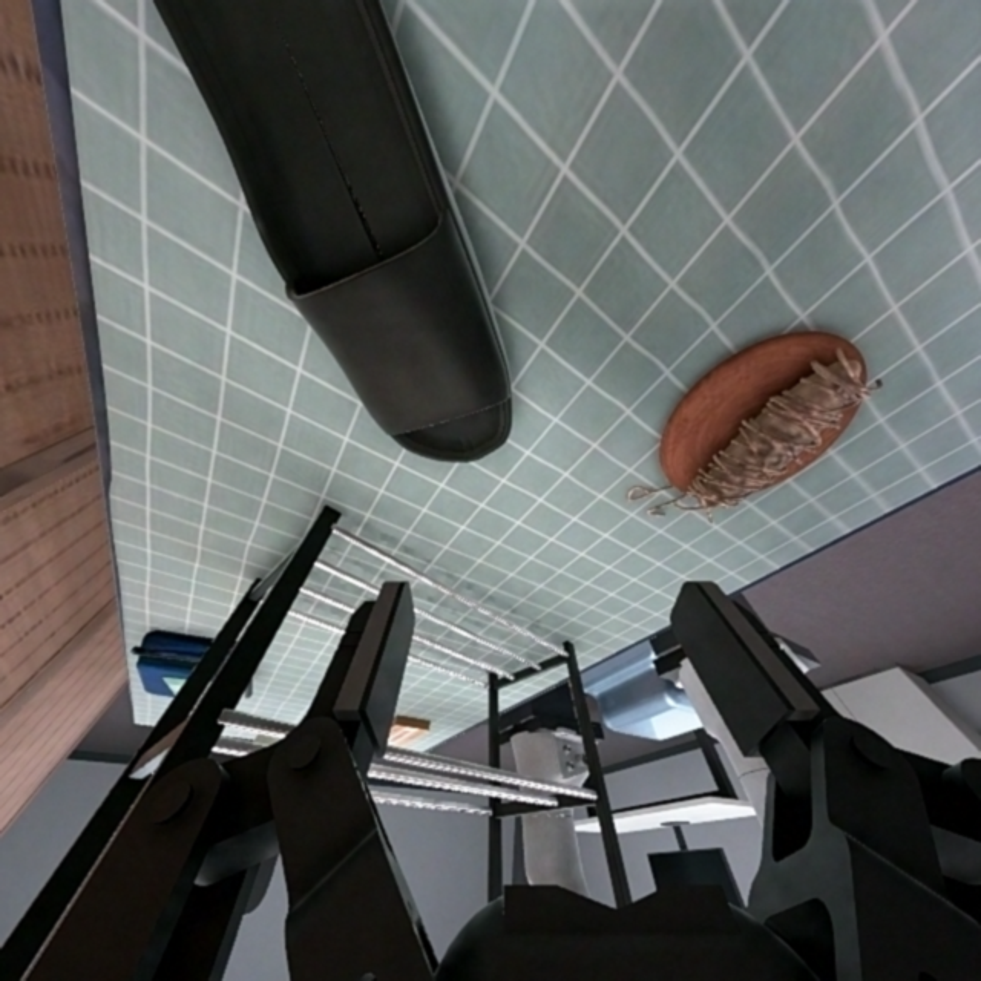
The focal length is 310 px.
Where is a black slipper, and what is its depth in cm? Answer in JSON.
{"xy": [318, 118], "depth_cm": 14.4}
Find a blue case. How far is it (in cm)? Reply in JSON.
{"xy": [189, 649], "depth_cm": 47.0}
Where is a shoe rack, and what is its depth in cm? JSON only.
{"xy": [161, 750], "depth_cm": 20.7}
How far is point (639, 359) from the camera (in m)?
0.235
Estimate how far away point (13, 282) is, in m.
0.275
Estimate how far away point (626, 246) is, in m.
0.193
